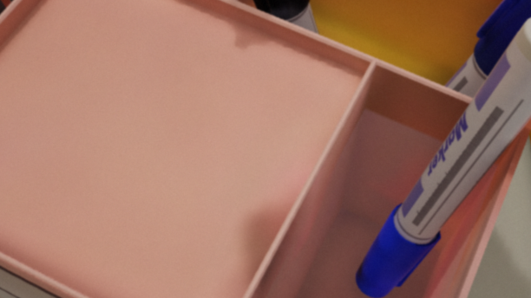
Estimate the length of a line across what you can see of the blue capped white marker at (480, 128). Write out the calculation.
Physical size ~ 1.4 cm
Edge pixels: (462, 114), (506, 147)
Size in the image = sqrt((506 - 462)**2 + (147 - 114)**2) = 55 px
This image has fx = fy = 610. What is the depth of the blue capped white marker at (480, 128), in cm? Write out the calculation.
Distance from the camera = focal length * physical size / size in the image = 610 * 1.4 / 55 = 15.5 cm
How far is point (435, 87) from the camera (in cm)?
17.1
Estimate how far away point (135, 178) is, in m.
0.163
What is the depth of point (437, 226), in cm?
19.2
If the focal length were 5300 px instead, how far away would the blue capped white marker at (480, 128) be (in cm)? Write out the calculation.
Distance from the camera = focal length * physical size / size in the image = 5300 * 1.4 / 55 = 134.9 cm
